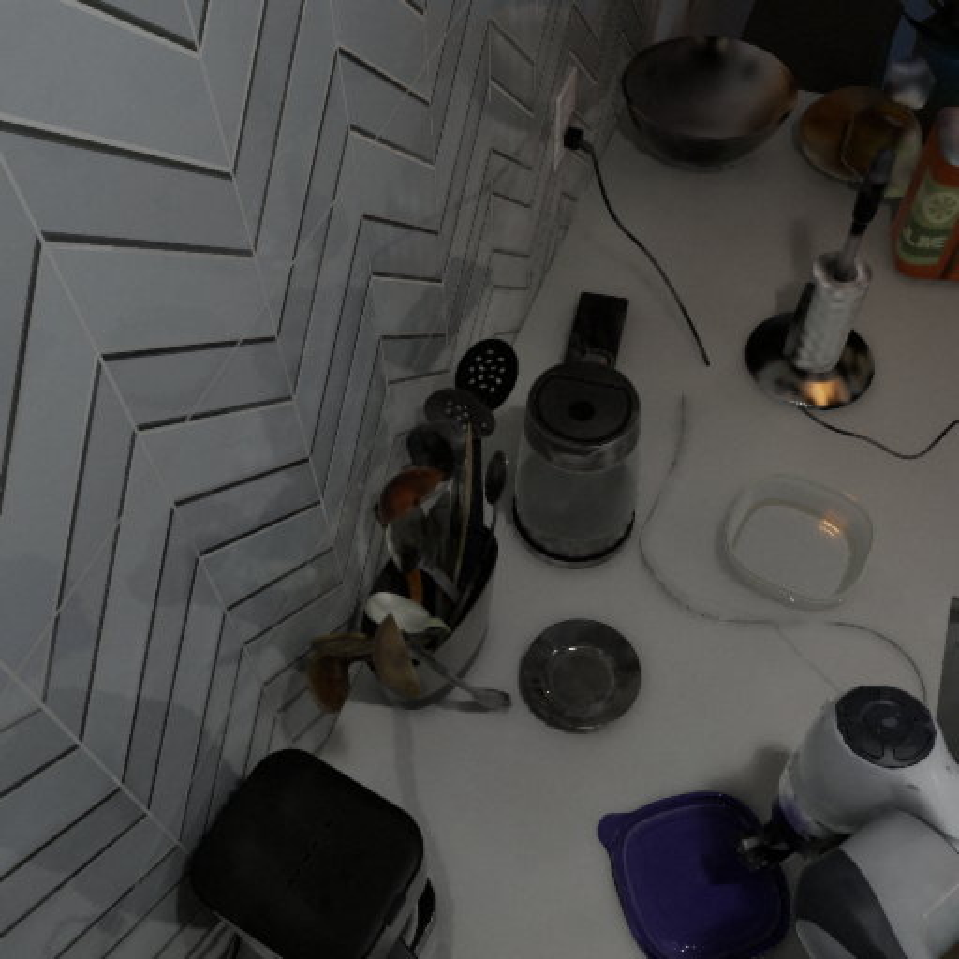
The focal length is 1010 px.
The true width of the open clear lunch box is 16.9 cm.
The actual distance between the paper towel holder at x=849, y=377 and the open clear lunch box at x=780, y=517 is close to 25.6 cm.
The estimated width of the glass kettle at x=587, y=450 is 13.7 cm.
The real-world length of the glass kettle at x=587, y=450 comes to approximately 24.6 cm.
